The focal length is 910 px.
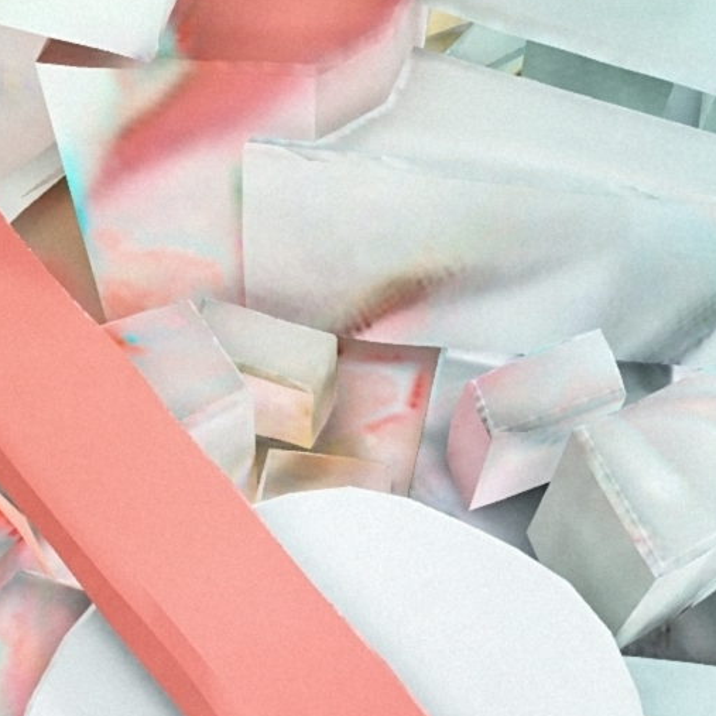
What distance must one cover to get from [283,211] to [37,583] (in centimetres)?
7.1

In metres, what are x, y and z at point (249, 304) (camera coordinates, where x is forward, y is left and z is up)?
(0.180, 0.020, 0.010)

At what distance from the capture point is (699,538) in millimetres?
122

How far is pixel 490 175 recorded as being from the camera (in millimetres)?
151

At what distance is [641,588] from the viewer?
0.123m

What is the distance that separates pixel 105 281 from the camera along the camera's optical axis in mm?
178

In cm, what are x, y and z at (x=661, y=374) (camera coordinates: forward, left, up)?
(18.7, -6.4, -0.4)

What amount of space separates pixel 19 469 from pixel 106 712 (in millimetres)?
29

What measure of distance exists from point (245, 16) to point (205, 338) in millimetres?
51

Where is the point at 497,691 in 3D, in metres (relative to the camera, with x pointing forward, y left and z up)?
(0.107, -0.017, -0.041)

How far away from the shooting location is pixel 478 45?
0.737ft

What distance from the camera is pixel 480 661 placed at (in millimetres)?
109

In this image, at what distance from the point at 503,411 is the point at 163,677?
70mm

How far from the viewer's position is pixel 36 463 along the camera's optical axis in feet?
0.352

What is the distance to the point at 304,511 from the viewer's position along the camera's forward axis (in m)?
0.121

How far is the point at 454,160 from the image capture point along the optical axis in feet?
0.499
